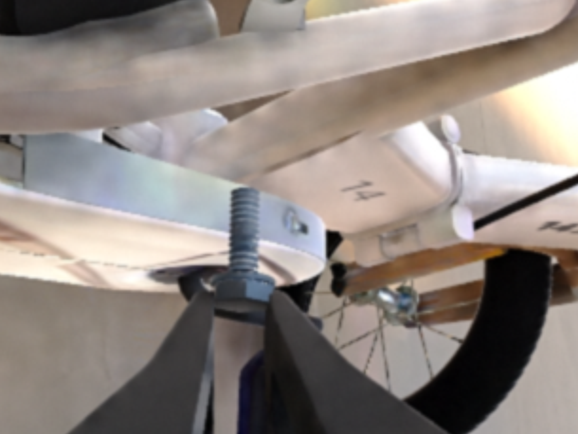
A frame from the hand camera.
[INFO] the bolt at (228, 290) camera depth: 0.108m
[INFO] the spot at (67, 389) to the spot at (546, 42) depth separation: 0.263m
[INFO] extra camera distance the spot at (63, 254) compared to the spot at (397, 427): 0.178m
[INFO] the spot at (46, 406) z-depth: 0.447m
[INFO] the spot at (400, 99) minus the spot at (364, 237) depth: -0.141m
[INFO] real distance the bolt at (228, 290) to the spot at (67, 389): 0.413m
